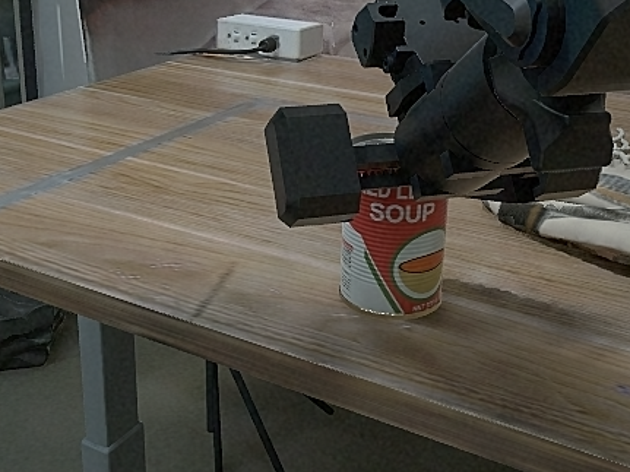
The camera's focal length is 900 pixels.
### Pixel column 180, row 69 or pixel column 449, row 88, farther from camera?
pixel column 180, row 69

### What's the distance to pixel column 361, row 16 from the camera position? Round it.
approx. 0.5 meters

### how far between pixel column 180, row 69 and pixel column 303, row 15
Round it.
approx. 0.2 meters

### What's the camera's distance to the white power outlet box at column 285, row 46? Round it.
approx. 1.2 meters

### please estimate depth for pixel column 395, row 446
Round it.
approx. 1.9 meters

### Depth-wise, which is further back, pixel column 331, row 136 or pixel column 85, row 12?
pixel column 85, row 12

